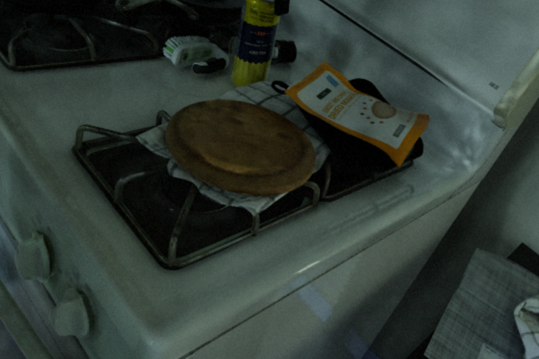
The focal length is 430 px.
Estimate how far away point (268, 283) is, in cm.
43.8
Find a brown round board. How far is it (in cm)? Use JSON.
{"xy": [276, 165], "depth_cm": 51.5}
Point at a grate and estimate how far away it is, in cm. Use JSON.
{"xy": [105, 191], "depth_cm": 47.2}
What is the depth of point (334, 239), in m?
0.509
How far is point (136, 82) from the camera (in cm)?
63.8
